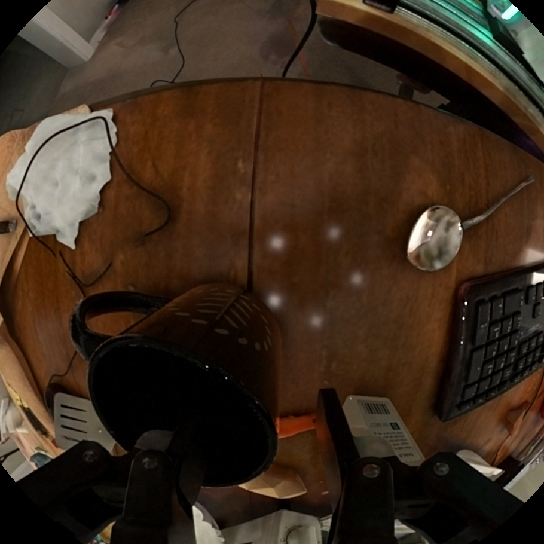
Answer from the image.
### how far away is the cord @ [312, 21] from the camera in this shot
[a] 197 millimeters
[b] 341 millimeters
[a]

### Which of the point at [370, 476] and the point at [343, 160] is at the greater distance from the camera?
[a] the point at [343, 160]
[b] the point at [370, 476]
[a]

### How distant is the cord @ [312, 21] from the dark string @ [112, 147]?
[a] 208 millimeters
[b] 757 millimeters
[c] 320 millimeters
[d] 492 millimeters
[c]

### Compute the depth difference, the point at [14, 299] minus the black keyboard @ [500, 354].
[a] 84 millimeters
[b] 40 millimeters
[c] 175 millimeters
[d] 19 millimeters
[b]

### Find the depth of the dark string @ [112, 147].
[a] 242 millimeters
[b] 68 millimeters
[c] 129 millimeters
[c]

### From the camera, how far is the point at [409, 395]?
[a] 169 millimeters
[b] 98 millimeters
[a]

